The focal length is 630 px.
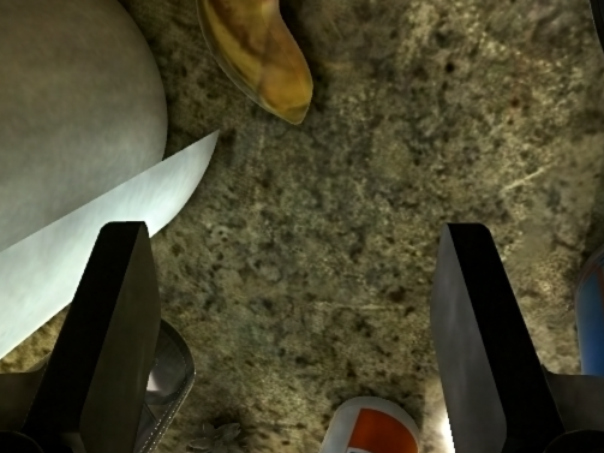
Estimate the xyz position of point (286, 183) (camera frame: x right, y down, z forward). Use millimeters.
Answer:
(-8, -21, 309)

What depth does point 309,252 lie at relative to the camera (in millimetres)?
321

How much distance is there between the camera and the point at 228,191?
0.321m

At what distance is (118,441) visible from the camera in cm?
7.9

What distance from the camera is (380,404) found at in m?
0.338

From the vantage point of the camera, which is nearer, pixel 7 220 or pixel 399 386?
pixel 7 220

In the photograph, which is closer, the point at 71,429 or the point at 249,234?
the point at 71,429

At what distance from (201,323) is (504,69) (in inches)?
8.48

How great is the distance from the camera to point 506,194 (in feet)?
0.907

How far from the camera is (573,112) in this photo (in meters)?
0.254

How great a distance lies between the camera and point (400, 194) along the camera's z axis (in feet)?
0.959

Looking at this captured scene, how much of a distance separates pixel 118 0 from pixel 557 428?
28.8 centimetres

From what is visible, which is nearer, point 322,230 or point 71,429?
point 71,429

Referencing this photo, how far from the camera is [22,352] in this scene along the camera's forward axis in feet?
1.402

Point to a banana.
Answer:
[259, 58]

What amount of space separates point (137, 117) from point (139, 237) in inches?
8.24

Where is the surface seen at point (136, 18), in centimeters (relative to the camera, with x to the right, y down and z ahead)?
(-7.9, -9.9, 29.8)

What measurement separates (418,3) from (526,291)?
13.9 centimetres
